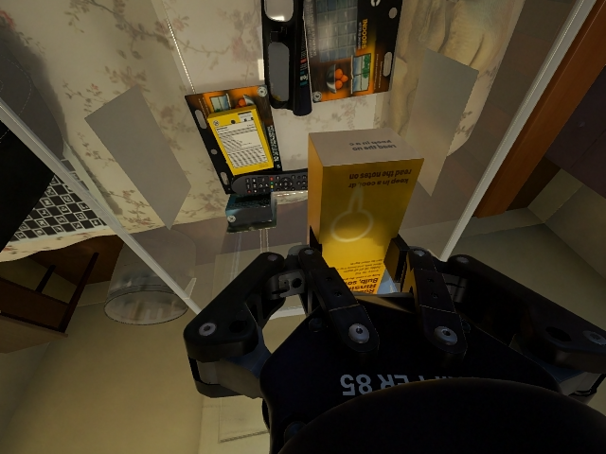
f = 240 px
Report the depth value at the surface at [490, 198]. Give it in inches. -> I'd say 20 inches.
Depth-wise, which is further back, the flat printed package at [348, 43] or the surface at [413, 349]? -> The flat printed package at [348, 43] is further.
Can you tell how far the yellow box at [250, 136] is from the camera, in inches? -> Its depth is about 16 inches.
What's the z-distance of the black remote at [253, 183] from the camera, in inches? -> Looks like 19 inches.
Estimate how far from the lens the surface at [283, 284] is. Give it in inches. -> Around 5 inches.
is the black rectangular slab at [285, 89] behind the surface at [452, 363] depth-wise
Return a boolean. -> true
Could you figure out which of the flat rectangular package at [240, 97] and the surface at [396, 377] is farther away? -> Probably the flat rectangular package at [240, 97].
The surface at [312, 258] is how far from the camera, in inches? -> 5 inches.
